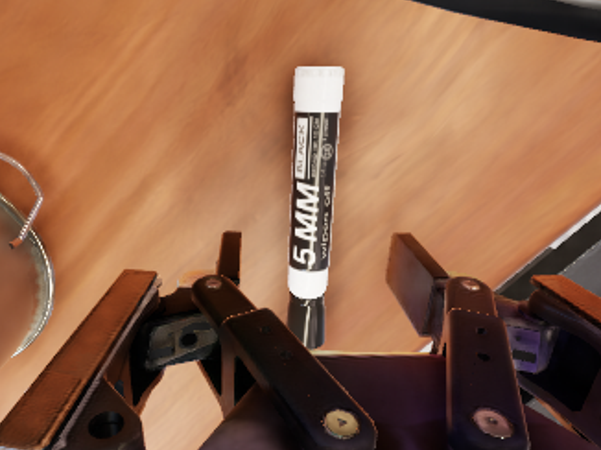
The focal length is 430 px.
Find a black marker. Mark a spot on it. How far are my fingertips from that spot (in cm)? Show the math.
Where the fingertips would meet: at (312, 248), depth ≈ 17.2 cm
Black marker: at (316, 87), depth ≈ 15.6 cm
Forward = object depth - fingertip depth = 15.6 - 17.2 = -1.6 cm
Right of the fingertips ≈ -0.1 cm
Down from the fingertips ≈ -5.9 cm
Total distance = sqrt(forward^2 + right^2 + down^2) = sqrt((-1.6)^2 + (-0.1)^2 + (-5.9)^2) = 6.1 cm
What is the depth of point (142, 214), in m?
0.188
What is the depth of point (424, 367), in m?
0.095
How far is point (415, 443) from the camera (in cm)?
7.6
